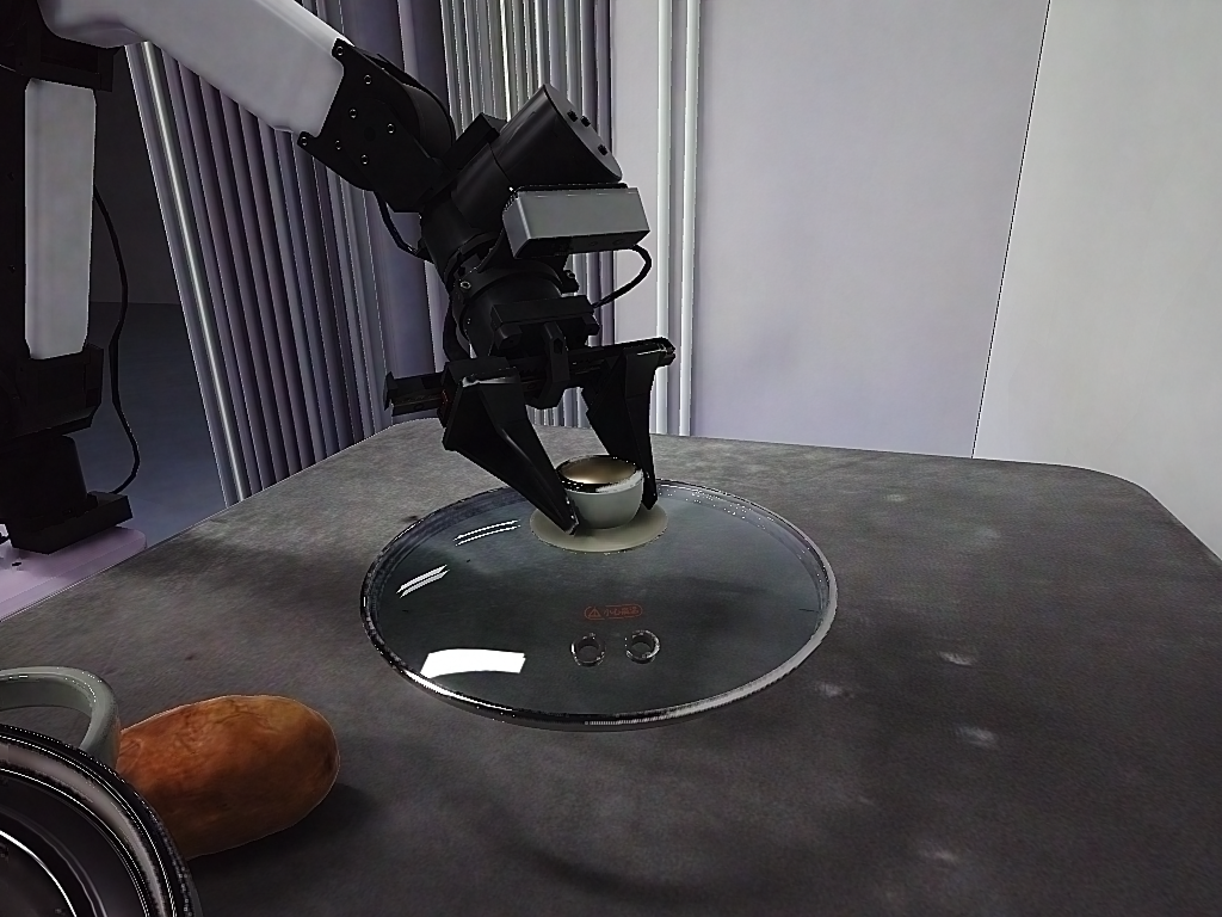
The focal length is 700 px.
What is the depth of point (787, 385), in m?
1.397
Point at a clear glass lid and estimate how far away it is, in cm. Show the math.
Location: (713, 567)
Endpoints: (360, 593), (837, 593)
Size in pixels = 837 − 360 = 477 px
Real size ≈ 22.8 cm
Distance from the camera = focal length × real size / size in pixels = 700 × 22.8 / 477 = 33.5 cm
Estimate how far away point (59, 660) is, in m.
0.406
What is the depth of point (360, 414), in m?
1.719
